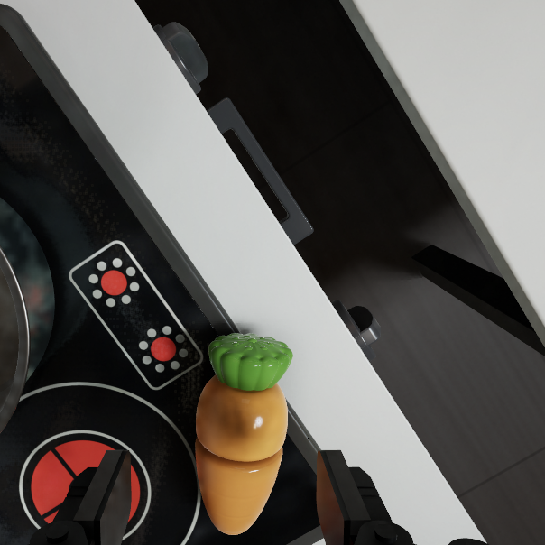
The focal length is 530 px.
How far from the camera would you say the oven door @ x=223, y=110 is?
0.375 meters
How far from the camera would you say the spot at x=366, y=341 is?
0.293 meters
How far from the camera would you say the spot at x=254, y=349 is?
0.209 meters
